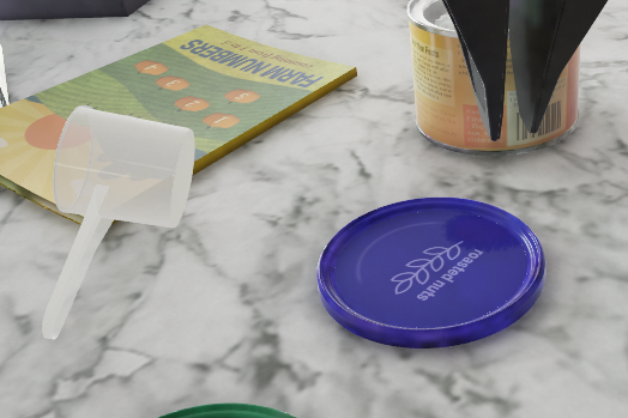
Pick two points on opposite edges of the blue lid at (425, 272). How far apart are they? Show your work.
Physical span ≈ 8.6 cm
Edges: (316, 272), (545, 272)
Span in the image = 545 − 316 = 229 px
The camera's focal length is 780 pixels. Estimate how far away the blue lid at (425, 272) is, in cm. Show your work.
Distance = focal length × physical span / span in the image = 780 × 8.6 / 229 = 29.3 cm
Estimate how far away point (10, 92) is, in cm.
50.1
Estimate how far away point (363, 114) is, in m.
0.43
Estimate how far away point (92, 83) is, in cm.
45.7
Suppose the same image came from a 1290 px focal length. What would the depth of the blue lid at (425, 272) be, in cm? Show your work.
Distance = focal length × physical span / span in the image = 1290 × 8.6 / 229 = 48.4 cm
